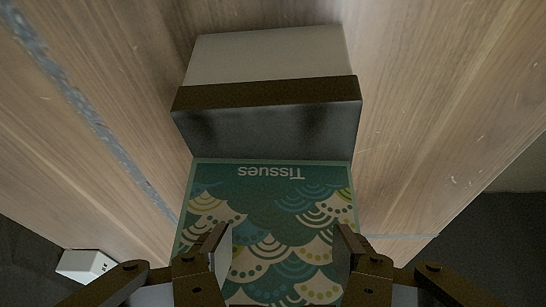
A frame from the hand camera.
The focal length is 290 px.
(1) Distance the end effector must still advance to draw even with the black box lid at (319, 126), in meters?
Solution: ~0.041 m.
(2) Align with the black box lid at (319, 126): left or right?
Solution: Right.
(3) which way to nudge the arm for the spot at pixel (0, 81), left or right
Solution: Left.
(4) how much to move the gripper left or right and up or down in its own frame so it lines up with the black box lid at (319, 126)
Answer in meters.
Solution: Right: 0.023 m, up: 0.059 m.
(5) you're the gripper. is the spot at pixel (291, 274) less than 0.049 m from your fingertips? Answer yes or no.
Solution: Yes.
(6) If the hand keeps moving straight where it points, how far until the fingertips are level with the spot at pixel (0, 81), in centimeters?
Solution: ~12.6 cm.
